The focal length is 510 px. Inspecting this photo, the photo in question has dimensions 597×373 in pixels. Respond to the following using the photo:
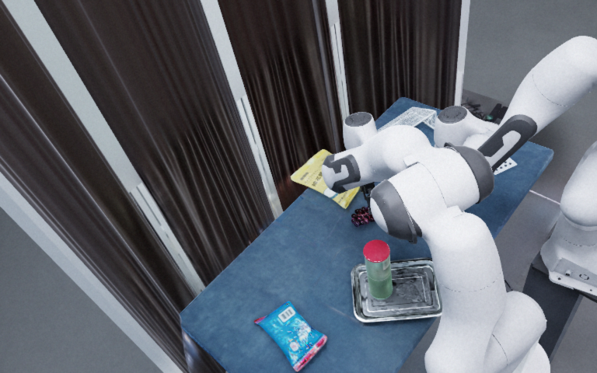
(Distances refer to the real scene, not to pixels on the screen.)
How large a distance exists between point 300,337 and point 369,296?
233 mm

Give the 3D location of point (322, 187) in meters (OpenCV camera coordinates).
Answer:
(0.080, 0.004, 1.718)

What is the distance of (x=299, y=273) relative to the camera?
5.081 ft

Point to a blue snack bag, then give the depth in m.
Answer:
[288, 323], 1.409 m

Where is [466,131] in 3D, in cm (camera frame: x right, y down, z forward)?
(40.9, -13.4, 124.6)

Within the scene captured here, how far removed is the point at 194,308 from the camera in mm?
1532

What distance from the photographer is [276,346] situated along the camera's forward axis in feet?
4.622

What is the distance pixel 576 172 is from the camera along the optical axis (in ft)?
3.735

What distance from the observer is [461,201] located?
2.801ft

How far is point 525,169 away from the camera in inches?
65.12

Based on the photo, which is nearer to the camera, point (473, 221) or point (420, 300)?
point (473, 221)

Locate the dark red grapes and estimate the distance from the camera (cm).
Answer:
(361, 217), 160.4 cm

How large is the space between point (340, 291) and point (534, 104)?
0.741m

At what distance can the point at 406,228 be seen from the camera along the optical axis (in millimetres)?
848

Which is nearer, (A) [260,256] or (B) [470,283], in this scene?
(B) [470,283]

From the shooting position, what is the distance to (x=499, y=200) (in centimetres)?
159.3

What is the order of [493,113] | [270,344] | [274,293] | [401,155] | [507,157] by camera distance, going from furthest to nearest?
[493,113] > [274,293] > [270,344] > [507,157] > [401,155]

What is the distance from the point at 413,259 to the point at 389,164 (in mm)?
640

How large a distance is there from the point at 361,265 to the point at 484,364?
622mm
